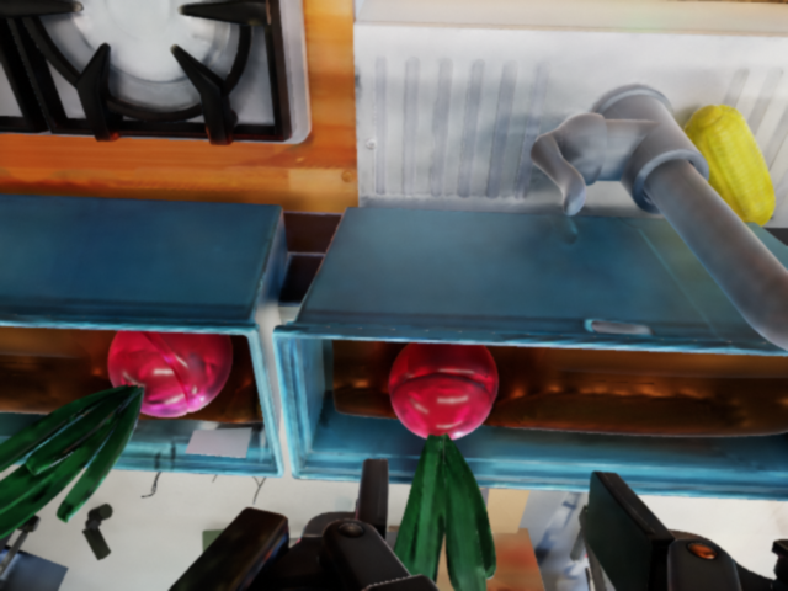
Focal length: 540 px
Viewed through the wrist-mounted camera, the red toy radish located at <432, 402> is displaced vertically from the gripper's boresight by 0.3cm up.
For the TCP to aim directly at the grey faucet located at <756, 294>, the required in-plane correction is 9.4cm to the right and 5.6cm up.
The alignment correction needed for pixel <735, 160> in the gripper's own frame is 16.1cm to the right and 11.6cm up.
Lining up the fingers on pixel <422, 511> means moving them 1.6cm to the left and 4.0cm down.
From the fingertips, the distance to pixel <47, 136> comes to 33.9cm.
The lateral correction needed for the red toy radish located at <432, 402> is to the left.
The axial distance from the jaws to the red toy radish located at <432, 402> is 7.3cm.
